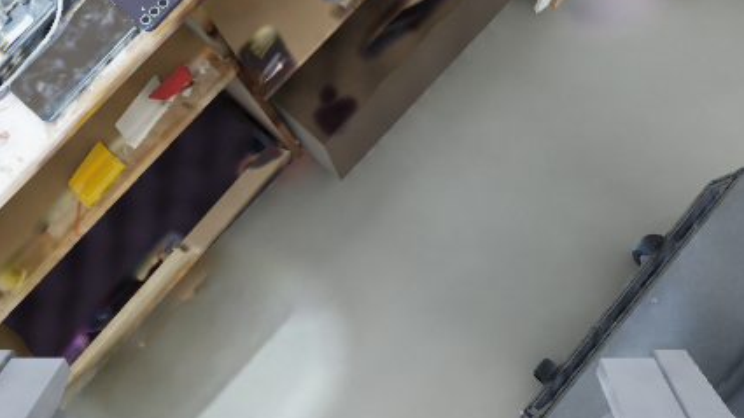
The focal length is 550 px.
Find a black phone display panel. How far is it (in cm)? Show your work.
Position in the image: (102, 34)
Endpoints: (28, 106), (118, 8)
Size in pixels = sqrt((118 - 28)**2 + (106 - 8)**2) = 133 px
Actual size ~ 15.3 cm
Depth = focal length * actual size / size in pixels = 550 * 15.3 / 133 = 63.3 cm
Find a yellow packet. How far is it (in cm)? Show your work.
Position in the image: (107, 167)
Endpoints: (77, 195), (113, 153)
Size in pixels = sqrt((113 - 77)**2 + (195 - 153)**2) = 55 px
Actual size ~ 7.9 cm
Depth = focal length * actual size / size in pixels = 550 * 7.9 / 55 = 79.0 cm
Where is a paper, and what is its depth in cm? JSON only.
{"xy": [135, 132], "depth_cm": 81.1}
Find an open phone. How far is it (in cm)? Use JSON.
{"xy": [4, 41], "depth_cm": 63.4}
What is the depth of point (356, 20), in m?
1.16
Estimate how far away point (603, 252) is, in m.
1.30
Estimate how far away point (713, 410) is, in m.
0.07
